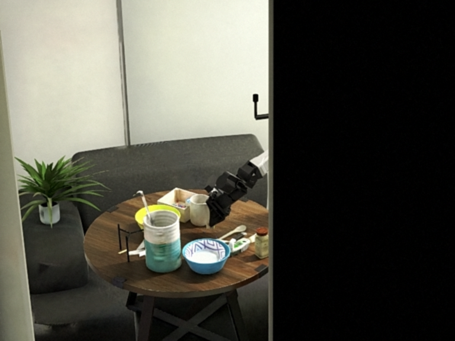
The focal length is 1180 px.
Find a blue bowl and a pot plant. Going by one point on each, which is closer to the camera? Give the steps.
Blue bowl: pixel (213, 266), depth: about 426.5 cm
Pot plant: pixel (50, 183), depth: about 548.9 cm
Depths: 426.5 < 548.9
Answer: blue bowl
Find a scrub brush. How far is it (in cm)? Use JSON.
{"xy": [244, 243], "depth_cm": 444.7}
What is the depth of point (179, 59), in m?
5.761
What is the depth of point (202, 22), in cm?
569.8
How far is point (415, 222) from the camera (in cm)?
274.0
